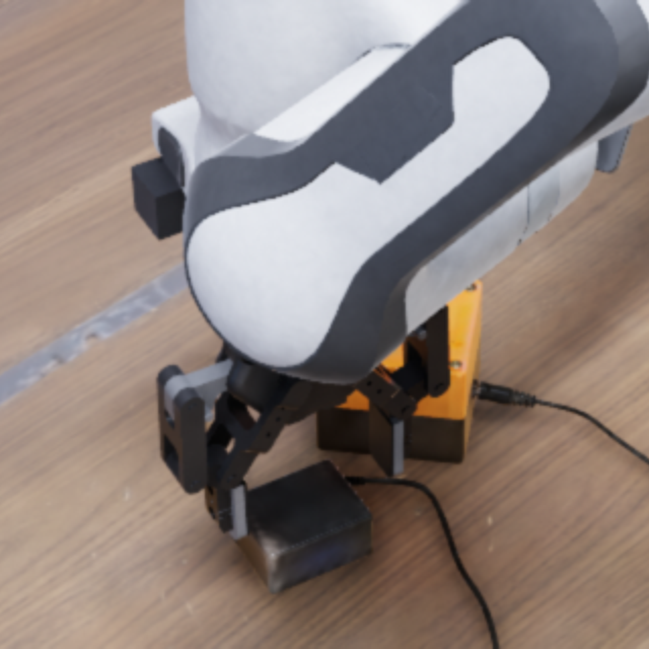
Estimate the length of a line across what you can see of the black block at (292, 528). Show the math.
Real span ≈ 6.4 cm
Edge pixels: (241, 549), (362, 502)
Span in the image = √((362 − 241)² + (549 − 502)²) = 130 px
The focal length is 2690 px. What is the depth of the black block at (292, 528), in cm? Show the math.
Depth = focal length × real span / span in the image = 2690 × 6.4 / 130 = 132.4 cm
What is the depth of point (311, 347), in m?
0.985
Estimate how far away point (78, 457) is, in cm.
136.6
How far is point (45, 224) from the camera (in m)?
1.497
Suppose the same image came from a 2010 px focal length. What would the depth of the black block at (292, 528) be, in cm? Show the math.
Depth = focal length × real span / span in the image = 2010 × 6.4 / 130 = 99.0 cm
